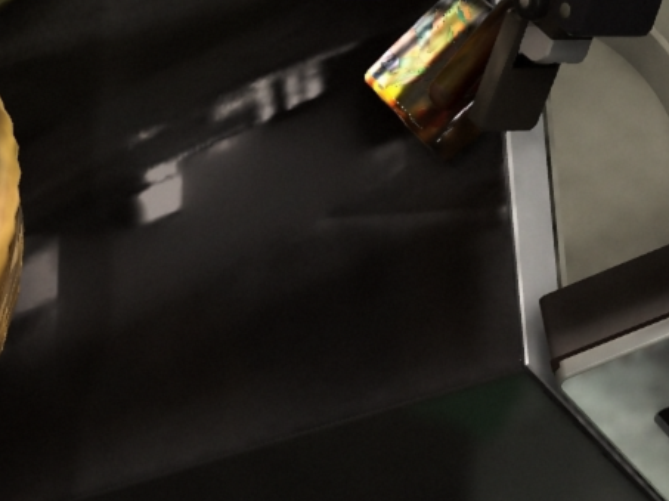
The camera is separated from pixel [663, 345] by 83.2 centimeters.
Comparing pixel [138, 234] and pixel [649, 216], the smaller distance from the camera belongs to pixel [138, 234].
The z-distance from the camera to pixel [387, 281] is 88.7 centimeters.
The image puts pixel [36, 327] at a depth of 94.9 centimeters.
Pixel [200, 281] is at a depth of 92.3 centimeters.
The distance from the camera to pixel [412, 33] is 91.2 centimeters.
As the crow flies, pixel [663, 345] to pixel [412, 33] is 14.3 centimeters.
